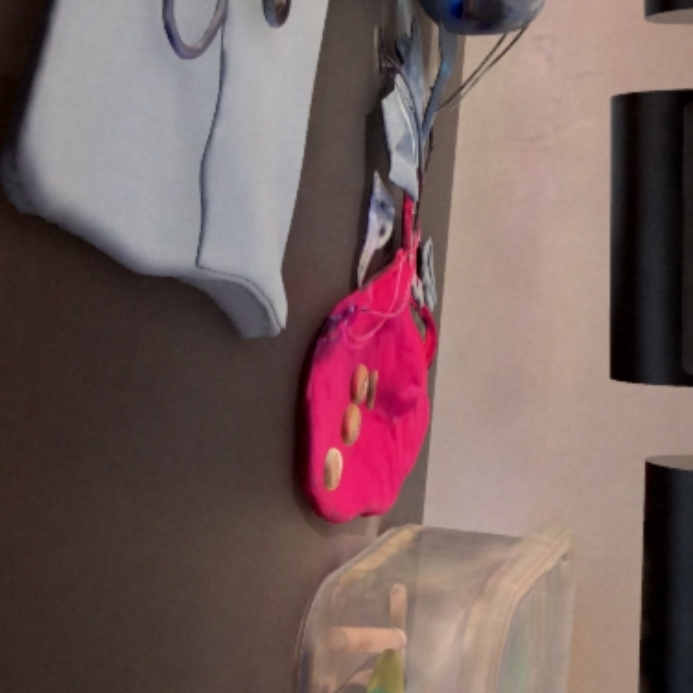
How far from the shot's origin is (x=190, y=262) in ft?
1.01

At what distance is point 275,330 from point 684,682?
209 mm

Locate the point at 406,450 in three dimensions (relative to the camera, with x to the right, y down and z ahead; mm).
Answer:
(17, 30, 462)

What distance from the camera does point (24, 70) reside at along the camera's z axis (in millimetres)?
249

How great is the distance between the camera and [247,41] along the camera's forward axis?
317mm

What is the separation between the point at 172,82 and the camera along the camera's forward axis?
0.30m

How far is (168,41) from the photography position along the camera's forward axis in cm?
29.4

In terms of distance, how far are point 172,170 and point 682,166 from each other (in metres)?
0.16

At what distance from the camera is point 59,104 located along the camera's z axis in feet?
0.82

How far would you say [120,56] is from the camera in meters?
0.27

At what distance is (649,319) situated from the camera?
156mm

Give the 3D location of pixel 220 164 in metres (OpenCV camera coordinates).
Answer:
(-0.025, -0.036, 0.310)

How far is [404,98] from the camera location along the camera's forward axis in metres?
0.43

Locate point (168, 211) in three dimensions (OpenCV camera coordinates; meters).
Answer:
(-0.034, -0.026, 0.300)
